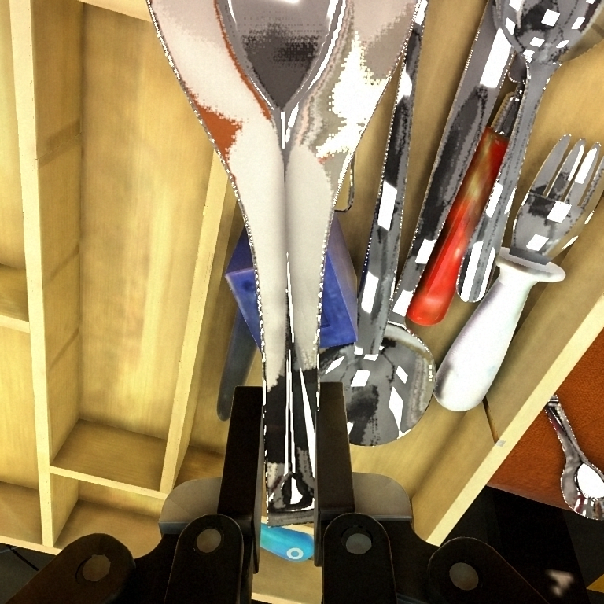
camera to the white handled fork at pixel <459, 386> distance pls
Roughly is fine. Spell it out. Nine inches.
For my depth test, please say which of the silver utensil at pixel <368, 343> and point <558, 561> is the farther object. Point <558, 561>.
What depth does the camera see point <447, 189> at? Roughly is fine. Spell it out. Seven inches.
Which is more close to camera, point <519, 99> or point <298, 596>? Point <519, 99>.
